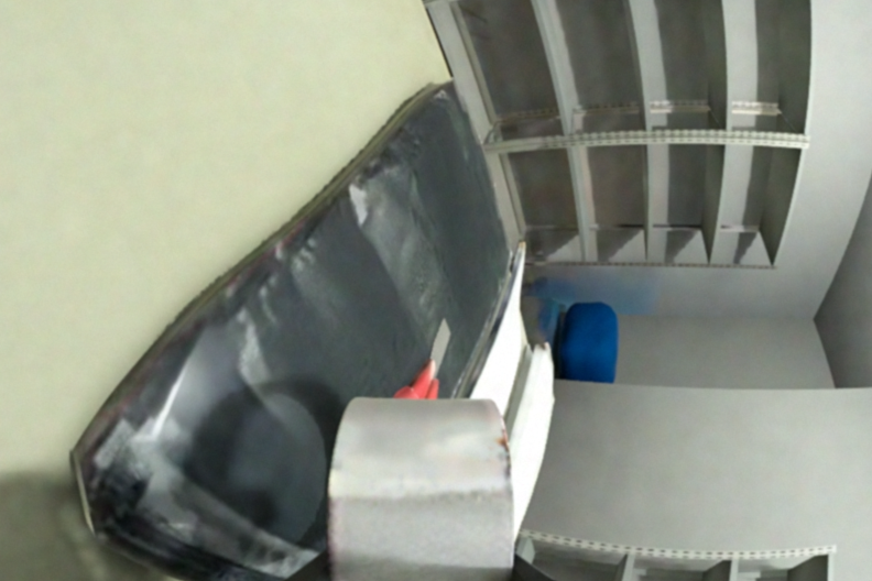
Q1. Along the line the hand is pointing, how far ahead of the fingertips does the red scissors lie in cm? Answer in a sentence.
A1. Moving straight along its axis, the tool tip reaches the level of the red scissors after 15.4 centimetres.

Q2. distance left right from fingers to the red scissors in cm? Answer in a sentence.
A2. Laterally, the red scissors lie away from the gripper tips by 0.8 centimetres to the right.

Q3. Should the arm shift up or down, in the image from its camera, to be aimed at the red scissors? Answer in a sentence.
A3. For pointing at the red scissors, the required shift in the wrist image is up.

